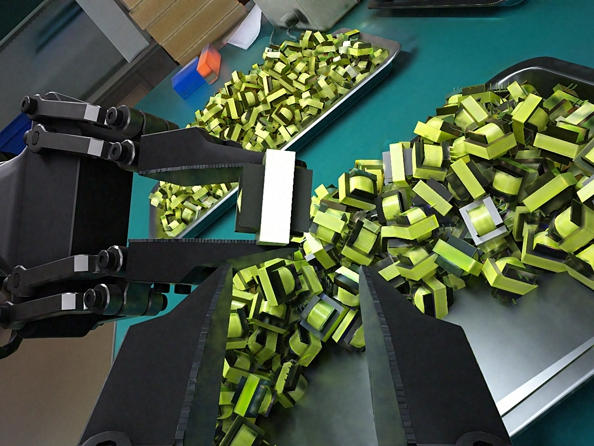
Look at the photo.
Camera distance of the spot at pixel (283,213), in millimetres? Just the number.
158
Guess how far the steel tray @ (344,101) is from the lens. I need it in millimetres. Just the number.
691
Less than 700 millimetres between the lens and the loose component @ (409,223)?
Yes.
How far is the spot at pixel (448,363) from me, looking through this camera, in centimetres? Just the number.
8.9
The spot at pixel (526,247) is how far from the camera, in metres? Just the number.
0.319
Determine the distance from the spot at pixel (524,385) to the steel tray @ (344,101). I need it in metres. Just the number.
0.464
